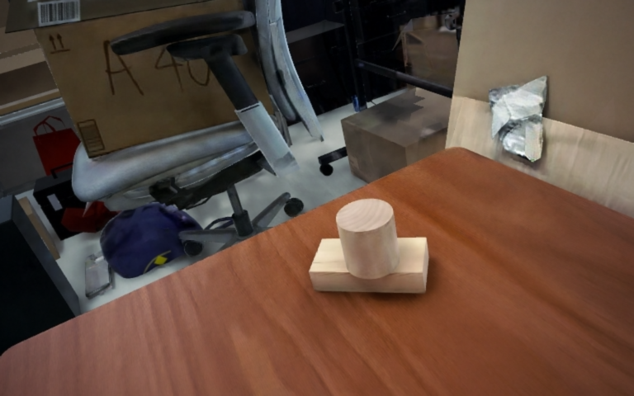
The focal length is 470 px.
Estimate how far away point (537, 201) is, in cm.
28.5
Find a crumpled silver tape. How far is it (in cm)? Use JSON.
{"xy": [519, 138], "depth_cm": 33.9}
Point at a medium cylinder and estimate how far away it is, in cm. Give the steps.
Pixel: (372, 242)
Endpoints: (361, 199), (377, 278)
Apparent span = sqrt((377 - 361)**2 + (278 - 199)**2) = 81 px
True span ~ 4.1 cm
Distance from the camera = focal length * true span / apparent span = 470 * 4.1 / 81 = 23.8 cm
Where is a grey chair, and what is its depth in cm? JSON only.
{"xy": [195, 167], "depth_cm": 106.2}
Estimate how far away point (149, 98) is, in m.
1.086
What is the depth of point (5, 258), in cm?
127.3
